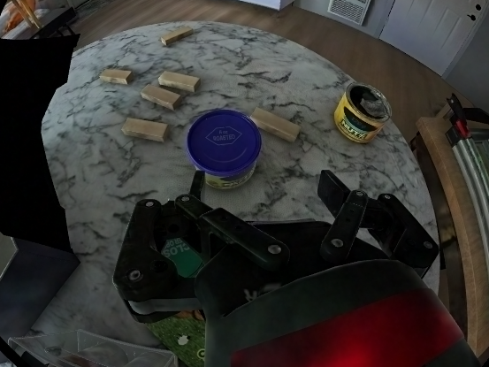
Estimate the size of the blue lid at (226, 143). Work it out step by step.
Actual size ≈ 8.6 cm
Edges: (185, 143), (261, 143)
Size in pixels = 261 - 185 = 76 px
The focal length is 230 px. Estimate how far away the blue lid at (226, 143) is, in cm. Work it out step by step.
Distance from the camera = focal length * actual size / size in pixels = 230 * 8.6 / 76 = 26.0 cm
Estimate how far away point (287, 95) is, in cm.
38.2
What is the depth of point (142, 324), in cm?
20.5
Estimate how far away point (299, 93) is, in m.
0.385
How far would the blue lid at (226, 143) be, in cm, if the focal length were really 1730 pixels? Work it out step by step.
Distance from the camera = focal length * actual size / size in pixels = 1730 * 8.6 / 76 = 195.8 cm
